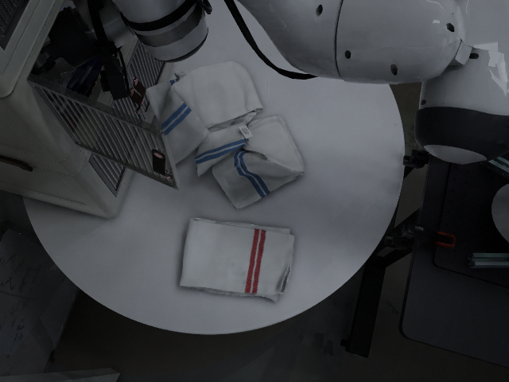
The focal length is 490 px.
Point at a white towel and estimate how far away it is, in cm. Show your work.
Location: (229, 142)
Edges: (212, 174), (291, 136)
Size in the image = √((291 − 212)² + (174 − 136)²) = 88 px
Real size ≈ 21.1 cm
Distance from the camera = focal length × real size / size in the image = 490 × 21.1 / 88 = 117.5 cm
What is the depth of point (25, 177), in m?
0.933
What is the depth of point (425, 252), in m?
0.987
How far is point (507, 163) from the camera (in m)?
1.020
